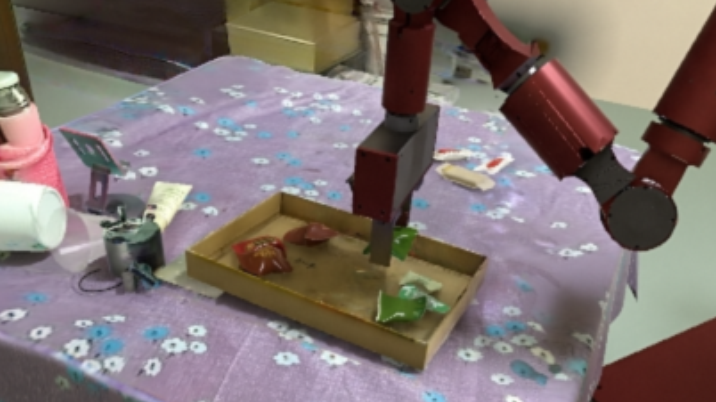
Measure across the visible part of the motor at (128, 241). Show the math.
True size ~ 6.3 cm
Edge pixels: (105, 245), (161, 237)
Apparent size = sqrt((161 - 105)**2 + (245 - 237)**2) = 57 px
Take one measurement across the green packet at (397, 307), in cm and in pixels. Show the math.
True size ~ 5.4 cm
Edge pixels: (377, 306), (425, 310)
Apparent size = sqrt((425 - 377)**2 + (310 - 306)**2) = 48 px
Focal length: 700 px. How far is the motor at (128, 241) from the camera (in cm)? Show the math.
Depth = focal length * true size / apparent size = 700 * 6.3 / 57 = 77.4 cm
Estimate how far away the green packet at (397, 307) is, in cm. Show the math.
Depth = focal length * true size / apparent size = 700 * 5.4 / 48 = 78.8 cm
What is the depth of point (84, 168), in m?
1.036
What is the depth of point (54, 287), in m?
0.803
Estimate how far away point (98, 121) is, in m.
1.142
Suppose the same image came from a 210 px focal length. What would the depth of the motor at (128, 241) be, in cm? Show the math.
Depth = focal length * true size / apparent size = 210 * 6.3 / 57 = 23.2 cm
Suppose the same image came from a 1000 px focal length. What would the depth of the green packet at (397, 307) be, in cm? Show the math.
Depth = focal length * true size / apparent size = 1000 * 5.4 / 48 = 112.5 cm
